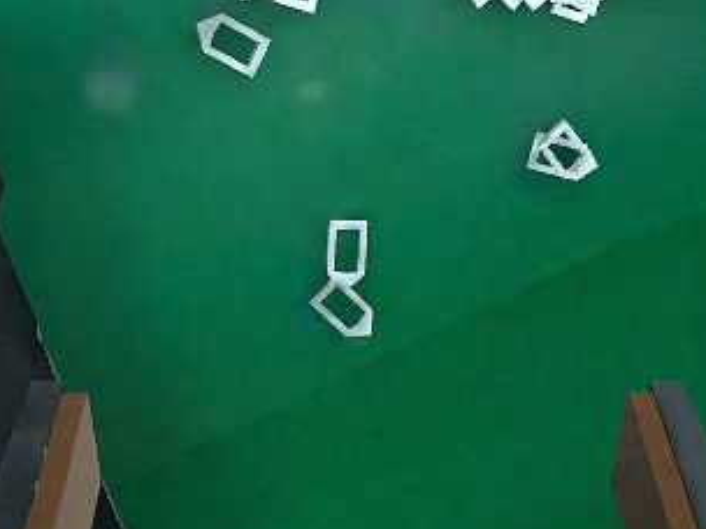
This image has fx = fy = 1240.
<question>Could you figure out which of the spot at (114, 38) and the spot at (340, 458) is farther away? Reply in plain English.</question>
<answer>The spot at (340, 458) is more distant.</answer>
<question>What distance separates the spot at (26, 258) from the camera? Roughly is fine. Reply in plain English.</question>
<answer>About 32 centimeters from the camera.</answer>
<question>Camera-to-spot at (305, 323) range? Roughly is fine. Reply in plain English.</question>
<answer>Somewhere near 35 centimeters.</answer>
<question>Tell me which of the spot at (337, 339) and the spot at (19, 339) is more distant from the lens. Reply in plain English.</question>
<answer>That would be the spot at (337, 339).</answer>
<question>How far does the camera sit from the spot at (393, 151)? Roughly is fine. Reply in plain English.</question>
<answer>35 centimeters.</answer>
